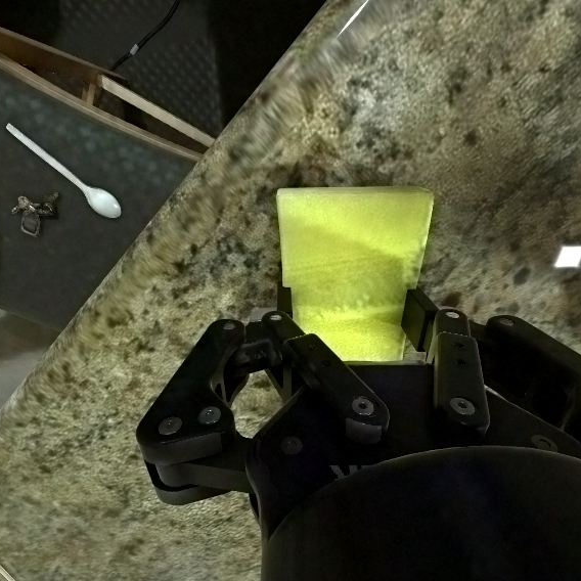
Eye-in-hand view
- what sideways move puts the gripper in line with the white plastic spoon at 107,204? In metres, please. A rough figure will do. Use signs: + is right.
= -0.30
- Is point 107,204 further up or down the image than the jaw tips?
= up
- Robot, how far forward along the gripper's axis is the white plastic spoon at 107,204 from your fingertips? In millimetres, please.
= 320
